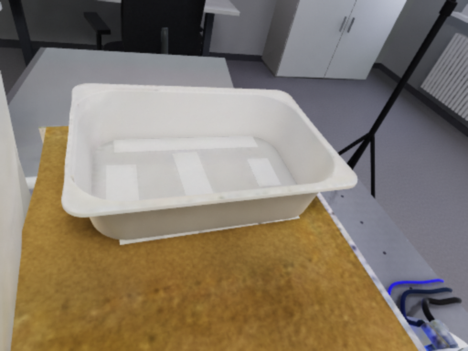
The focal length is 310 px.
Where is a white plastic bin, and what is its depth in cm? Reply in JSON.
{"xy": [131, 167], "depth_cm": 54.2}
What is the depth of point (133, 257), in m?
0.425
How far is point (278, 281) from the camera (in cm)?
44.3
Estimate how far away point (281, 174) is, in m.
0.611
